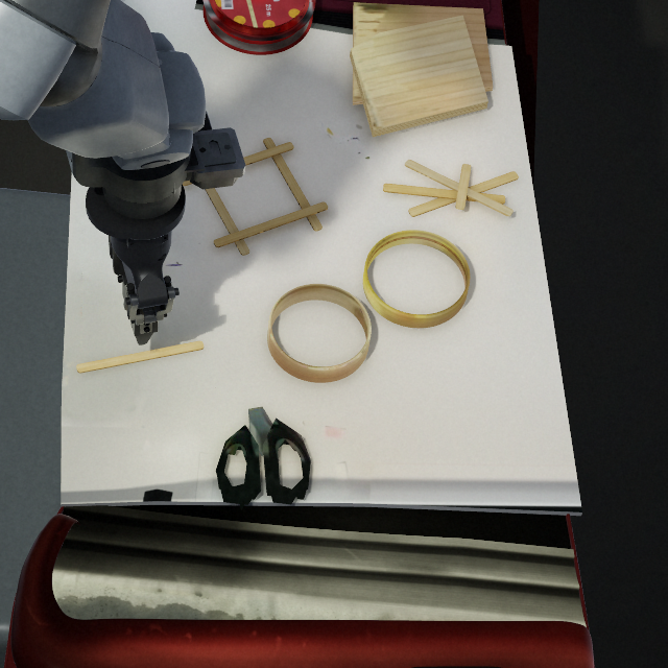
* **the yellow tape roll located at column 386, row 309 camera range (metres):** 2.20
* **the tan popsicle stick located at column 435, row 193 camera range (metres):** 2.29
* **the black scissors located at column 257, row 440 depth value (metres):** 2.13
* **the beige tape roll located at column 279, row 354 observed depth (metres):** 2.16
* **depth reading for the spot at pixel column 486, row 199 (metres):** 2.28
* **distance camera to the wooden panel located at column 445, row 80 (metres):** 2.35
